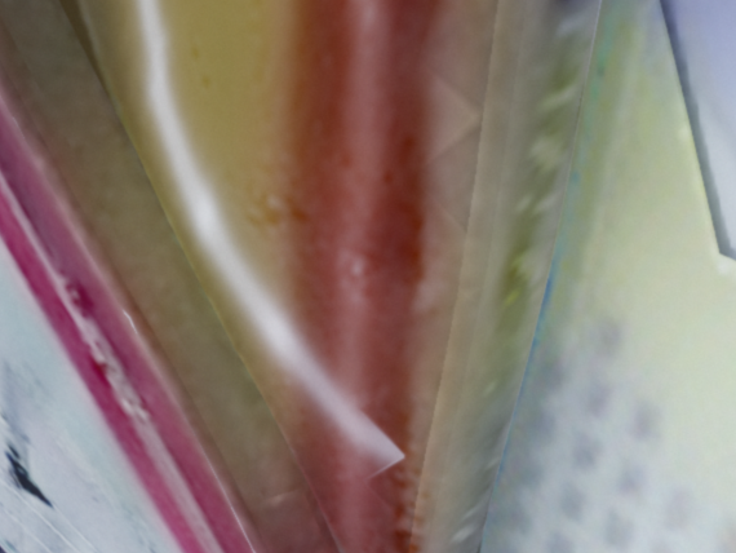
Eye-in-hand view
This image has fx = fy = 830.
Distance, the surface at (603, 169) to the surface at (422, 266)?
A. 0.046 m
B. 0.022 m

A

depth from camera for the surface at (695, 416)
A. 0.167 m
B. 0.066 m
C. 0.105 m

A

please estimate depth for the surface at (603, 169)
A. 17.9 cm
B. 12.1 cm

A

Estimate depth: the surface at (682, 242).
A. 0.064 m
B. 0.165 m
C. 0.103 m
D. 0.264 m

B

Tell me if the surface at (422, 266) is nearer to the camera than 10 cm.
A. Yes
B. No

B

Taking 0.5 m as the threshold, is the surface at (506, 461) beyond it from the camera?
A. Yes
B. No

B

